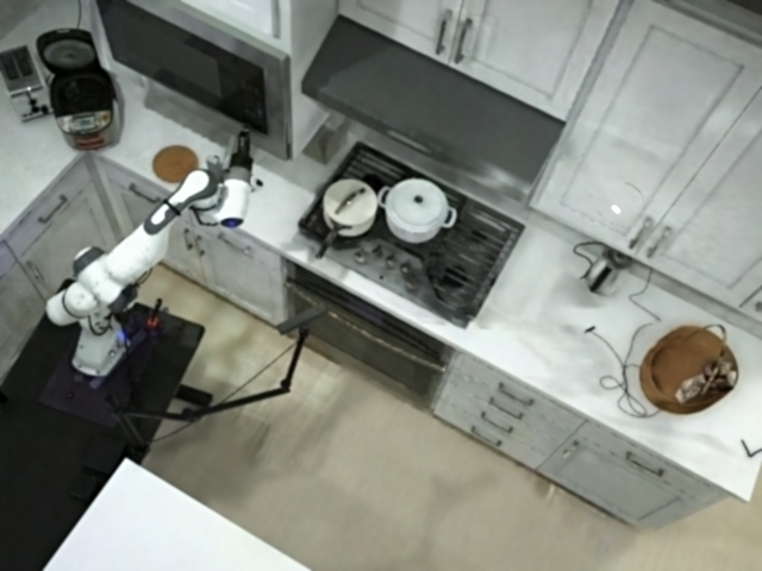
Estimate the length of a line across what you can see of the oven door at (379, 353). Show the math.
Physical span ≈ 75.4 cm
Endpoints: (288, 305), (439, 386)
Apparent span = sqrt((439 - 288)^2 + (386 - 305)^2) = 171 px
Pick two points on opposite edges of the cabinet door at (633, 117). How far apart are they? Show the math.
Physical span ≈ 35.2 cm
Endpoints: (588, 96), (709, 154)
Apparent span = sqrt((709 - 588)^2 + (154 - 96)^2) = 134 px
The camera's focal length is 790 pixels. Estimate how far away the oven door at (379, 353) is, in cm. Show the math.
Depth = focal length * physical span / apparent span = 790 * 75.4 / 171 = 348.3 cm
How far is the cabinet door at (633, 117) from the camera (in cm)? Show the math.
Depth = focal length * physical span / apparent span = 790 * 35.2 / 134 = 207.5 cm
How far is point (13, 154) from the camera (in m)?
3.15
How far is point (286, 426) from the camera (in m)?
3.70
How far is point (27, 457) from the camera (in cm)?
280.5
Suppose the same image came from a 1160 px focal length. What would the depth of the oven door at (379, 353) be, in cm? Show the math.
Depth = focal length * physical span / apparent span = 1160 * 75.4 / 171 = 511.5 cm
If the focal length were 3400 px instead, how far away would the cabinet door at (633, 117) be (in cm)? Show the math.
Depth = focal length * physical span / apparent span = 3400 * 35.2 / 134 = 893.1 cm
